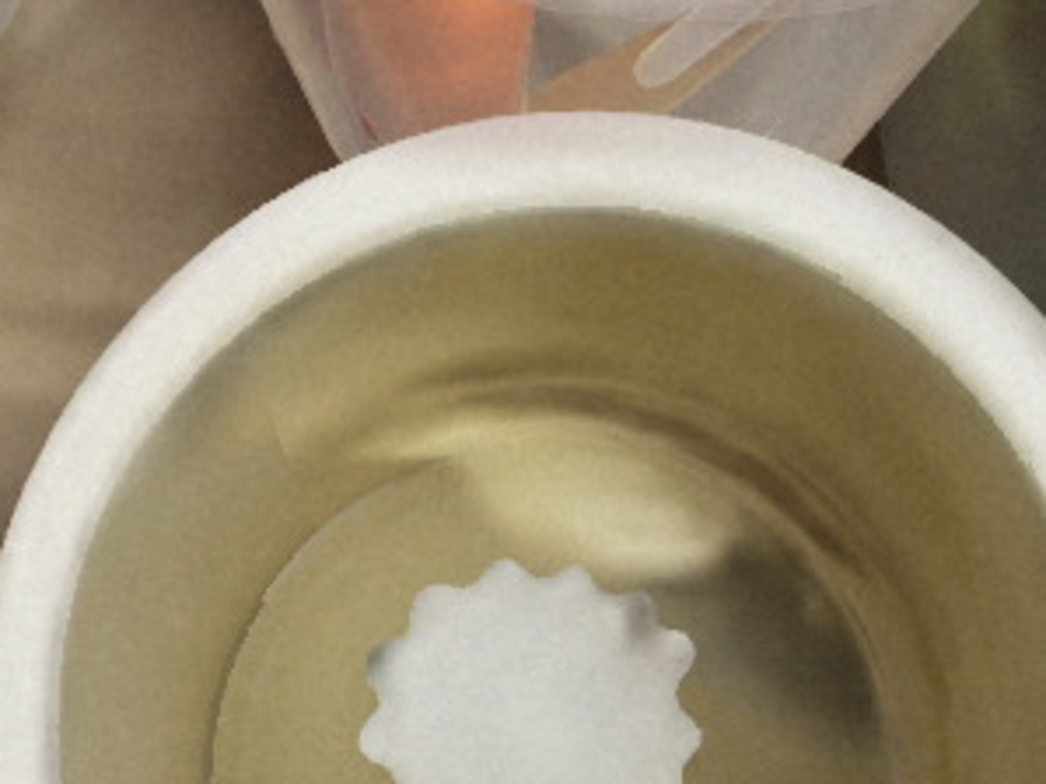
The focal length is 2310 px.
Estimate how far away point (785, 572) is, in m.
0.214
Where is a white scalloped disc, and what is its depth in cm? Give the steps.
Position in the image: (578, 701)
Edge pixels: (367, 717), (698, 735)
Apparent size = √((698 - 367)² + (735 - 717)²) = 331 px
Actual size ≈ 3.0 cm
Distance = focal length × actual size / apparent size = 2310 × 3.0 / 331 = 20.9 cm
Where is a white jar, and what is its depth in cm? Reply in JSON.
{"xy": [914, 607], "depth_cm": 18.9}
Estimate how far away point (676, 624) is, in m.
0.215
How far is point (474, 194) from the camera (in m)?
0.153
